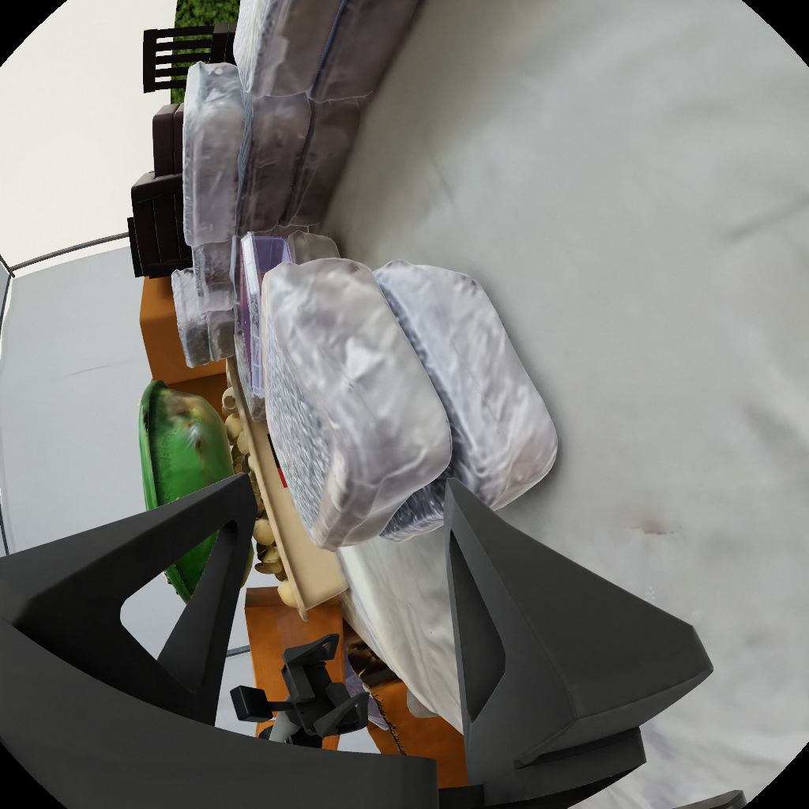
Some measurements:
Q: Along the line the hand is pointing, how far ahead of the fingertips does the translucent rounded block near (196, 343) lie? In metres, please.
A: 0.352 metres.
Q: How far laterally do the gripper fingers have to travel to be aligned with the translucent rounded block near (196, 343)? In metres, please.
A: Left by 0.269 metres.
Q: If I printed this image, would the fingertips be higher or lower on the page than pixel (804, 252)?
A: Lower.
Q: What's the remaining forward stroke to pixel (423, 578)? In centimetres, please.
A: 9.4 centimetres.
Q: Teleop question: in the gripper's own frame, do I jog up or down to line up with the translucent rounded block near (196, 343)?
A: Down.
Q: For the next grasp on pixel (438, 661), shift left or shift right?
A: Right.
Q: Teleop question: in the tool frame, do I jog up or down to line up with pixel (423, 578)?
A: Down.
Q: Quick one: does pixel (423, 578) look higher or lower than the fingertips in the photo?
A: Lower.
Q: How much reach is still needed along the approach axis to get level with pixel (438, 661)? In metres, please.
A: 0.062 metres.
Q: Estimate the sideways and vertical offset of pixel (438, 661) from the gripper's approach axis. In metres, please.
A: Right by 0.048 metres, down by 0.258 metres.
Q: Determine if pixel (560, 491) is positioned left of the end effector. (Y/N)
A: N.
